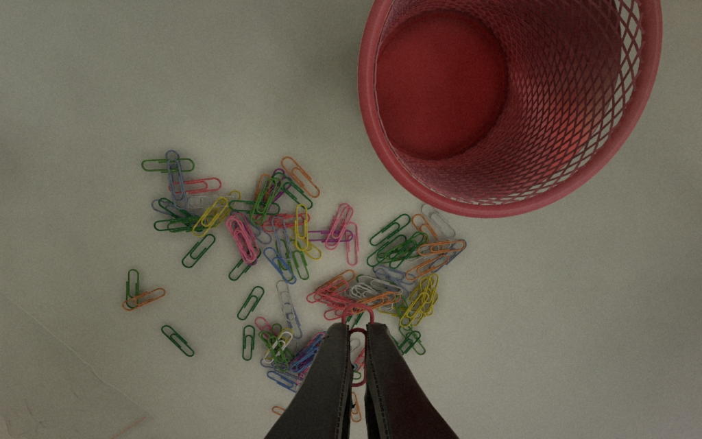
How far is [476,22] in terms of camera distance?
0.589 ft

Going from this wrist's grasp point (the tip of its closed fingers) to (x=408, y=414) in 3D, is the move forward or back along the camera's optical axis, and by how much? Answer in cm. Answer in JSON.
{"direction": "back", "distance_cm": 3.8}

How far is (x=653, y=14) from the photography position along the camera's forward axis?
10.3 cm

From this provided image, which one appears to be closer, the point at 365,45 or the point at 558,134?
the point at 365,45

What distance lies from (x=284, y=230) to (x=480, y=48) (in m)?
0.152

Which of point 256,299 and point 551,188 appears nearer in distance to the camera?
point 551,188

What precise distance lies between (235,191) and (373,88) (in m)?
0.131

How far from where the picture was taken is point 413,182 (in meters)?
0.119

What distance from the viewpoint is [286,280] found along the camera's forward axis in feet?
0.770

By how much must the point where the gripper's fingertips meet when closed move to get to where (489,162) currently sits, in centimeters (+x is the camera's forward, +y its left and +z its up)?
(7.9, -6.6, 6.1)

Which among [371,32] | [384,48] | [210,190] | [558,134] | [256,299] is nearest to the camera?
[371,32]

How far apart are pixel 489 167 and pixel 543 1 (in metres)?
0.067

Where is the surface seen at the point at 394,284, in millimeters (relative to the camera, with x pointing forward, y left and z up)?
(239, -30, -44)

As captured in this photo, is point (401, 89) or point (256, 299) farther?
point (256, 299)

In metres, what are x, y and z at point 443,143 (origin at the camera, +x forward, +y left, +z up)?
(0.202, -0.053, 0.044)

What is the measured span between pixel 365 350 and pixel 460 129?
0.488 feet

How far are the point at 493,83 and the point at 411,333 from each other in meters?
0.171

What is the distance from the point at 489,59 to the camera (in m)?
0.187

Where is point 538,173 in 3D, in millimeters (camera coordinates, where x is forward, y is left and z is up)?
(134, -72, 18)

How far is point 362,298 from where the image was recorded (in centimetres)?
23.4

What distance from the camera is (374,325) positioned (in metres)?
0.087

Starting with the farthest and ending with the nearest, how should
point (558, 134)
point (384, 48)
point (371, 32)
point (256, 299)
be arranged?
point (256, 299) → point (384, 48) → point (558, 134) → point (371, 32)

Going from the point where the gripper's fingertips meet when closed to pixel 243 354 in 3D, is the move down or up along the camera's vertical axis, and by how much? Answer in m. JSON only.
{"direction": "down", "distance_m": 0.066}

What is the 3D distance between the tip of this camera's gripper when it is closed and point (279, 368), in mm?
192

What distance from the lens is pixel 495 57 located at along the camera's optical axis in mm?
187

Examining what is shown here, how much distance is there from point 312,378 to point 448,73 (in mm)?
175

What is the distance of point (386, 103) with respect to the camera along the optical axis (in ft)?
0.636
